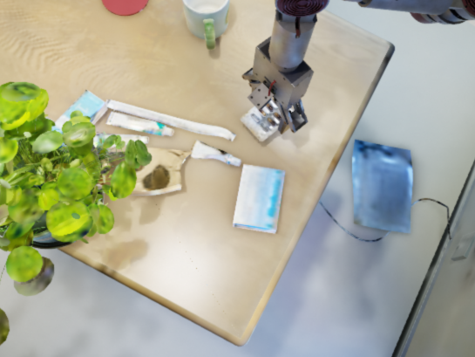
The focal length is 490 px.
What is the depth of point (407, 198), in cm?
163.2
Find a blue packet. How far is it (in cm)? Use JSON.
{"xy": [383, 192], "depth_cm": 162.3}
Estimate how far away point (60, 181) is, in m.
0.630
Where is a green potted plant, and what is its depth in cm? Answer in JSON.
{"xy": [42, 200], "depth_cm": 61.4}
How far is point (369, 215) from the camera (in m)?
1.597
